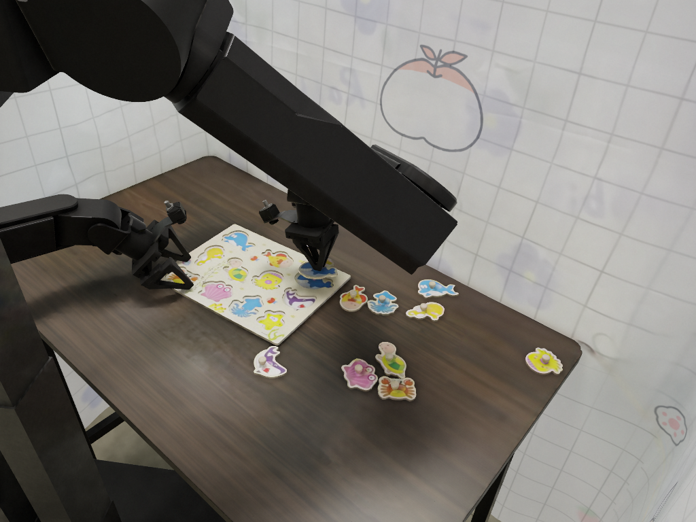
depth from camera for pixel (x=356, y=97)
1.079 m

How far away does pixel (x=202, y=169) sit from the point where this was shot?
1.384 m

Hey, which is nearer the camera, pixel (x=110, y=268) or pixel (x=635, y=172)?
Pixel (x=635, y=172)

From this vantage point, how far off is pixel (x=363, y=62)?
1.035 m

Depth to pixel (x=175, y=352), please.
0.907 m

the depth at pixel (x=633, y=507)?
1.042 m

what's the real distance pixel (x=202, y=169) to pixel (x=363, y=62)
0.541 m

